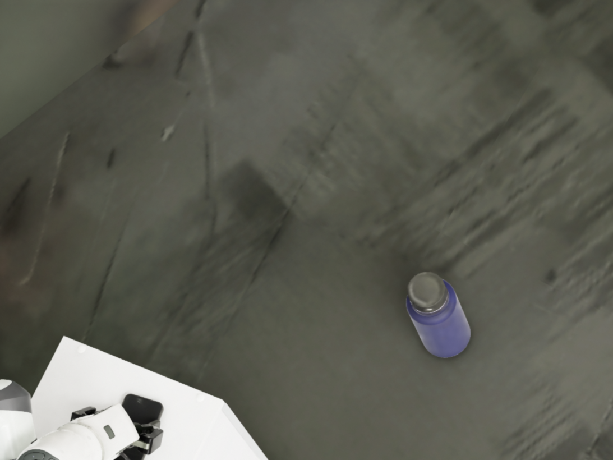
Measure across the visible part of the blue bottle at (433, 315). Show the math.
Actual size ≈ 9.0 cm
Edge pixels: (414, 324), (460, 304)
Size in the image = sqrt((460 - 414)^2 + (324 - 304)^2) = 50 px
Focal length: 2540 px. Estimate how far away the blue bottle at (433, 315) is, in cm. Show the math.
Depth = focal length * actual size / size in the image = 2540 * 9.0 / 50 = 457.2 cm
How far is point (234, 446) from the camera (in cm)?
414.2
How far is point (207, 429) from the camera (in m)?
4.00
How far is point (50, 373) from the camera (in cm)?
408.6
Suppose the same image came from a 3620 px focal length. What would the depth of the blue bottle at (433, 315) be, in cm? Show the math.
Depth = focal length * actual size / size in the image = 3620 * 9.0 / 50 = 651.6 cm
